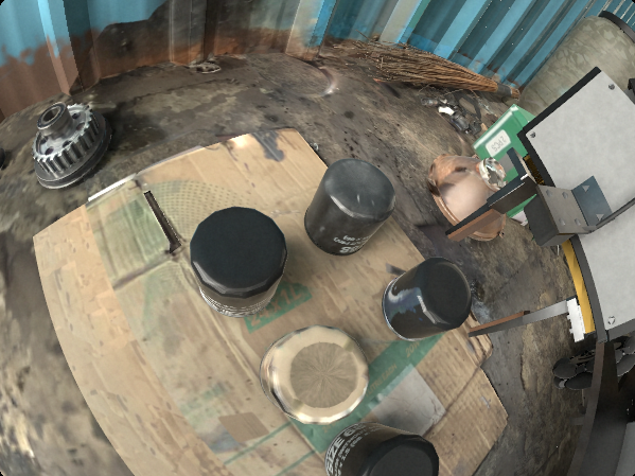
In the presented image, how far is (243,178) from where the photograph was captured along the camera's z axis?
0.886ft

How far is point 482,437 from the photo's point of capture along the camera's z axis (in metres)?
0.202

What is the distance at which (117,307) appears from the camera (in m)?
0.177

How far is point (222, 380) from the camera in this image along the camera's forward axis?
18.0 cm

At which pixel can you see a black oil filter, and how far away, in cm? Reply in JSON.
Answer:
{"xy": [337, 213], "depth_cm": 20.7}

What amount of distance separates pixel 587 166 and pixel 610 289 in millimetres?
68

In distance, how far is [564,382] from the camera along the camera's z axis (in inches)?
8.06

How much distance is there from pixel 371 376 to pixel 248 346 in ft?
0.356

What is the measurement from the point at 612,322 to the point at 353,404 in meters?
0.156

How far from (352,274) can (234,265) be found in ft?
0.417

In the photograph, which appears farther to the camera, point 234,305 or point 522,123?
point 522,123

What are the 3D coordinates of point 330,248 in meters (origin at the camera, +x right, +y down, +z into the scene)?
(0.012, 0.010, 0.249)

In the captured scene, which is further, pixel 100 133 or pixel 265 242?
pixel 100 133

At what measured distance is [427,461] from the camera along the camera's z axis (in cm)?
12.8

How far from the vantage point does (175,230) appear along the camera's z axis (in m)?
0.223

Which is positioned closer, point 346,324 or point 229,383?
point 229,383

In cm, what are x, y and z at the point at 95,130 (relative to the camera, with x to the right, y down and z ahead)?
(-24.9, -12.0, 21.7)

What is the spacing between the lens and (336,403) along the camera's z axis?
142 millimetres

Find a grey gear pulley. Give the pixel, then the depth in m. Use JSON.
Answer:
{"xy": [58, 145], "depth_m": 0.185}
